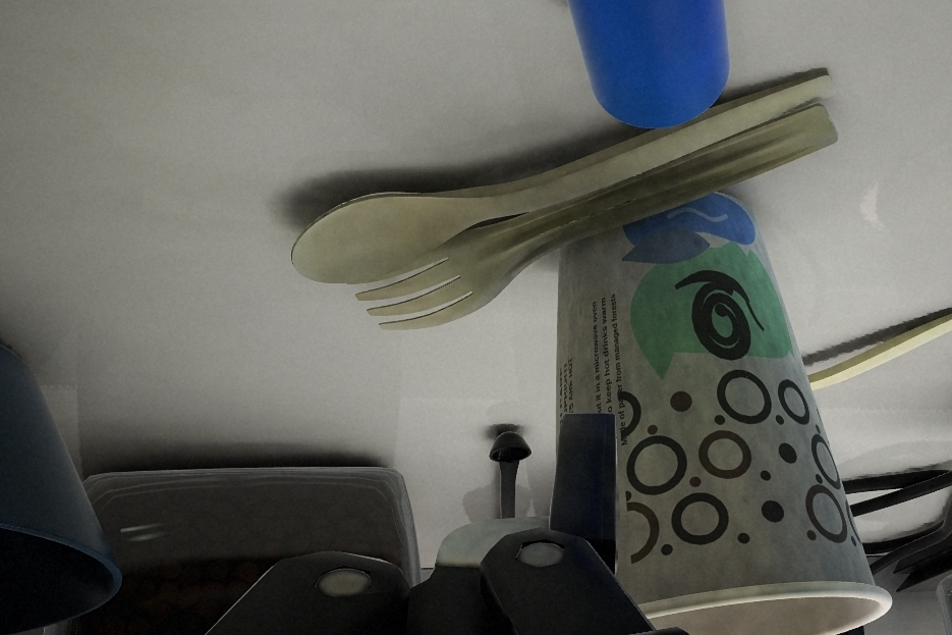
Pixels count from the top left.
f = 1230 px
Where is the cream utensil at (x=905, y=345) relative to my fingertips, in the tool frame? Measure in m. The TCP reaches the cream utensil at (x=905, y=345) after a tool-frame translation of 0.082 metres right, 0.074 metres down and 0.264 metres forward.
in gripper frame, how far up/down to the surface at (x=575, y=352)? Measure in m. The up/down move of the end effector in its own frame that lines it up with the surface at (x=575, y=352) is 0.036 metres down.
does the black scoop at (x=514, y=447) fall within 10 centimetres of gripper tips no
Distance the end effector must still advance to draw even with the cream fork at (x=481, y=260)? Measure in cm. 17.3 centimetres ahead.
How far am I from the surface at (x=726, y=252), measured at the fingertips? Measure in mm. Approximately 162 millimetres.
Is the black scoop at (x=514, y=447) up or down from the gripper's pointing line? In the gripper's own frame, the vertical direction toward the black scoop at (x=514, y=447) is down.
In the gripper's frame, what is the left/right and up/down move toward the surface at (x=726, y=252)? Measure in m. The alignment correction needed for the surface at (x=726, y=252) in gripper coordinates is 0.006 metres right and 0.011 metres down.
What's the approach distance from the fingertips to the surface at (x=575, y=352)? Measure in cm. 15.1 centimetres from the fingertips.
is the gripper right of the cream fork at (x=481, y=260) yes
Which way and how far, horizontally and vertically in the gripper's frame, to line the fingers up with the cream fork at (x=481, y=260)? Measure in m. The gripper should go 0.061 metres left and 0.017 metres down.
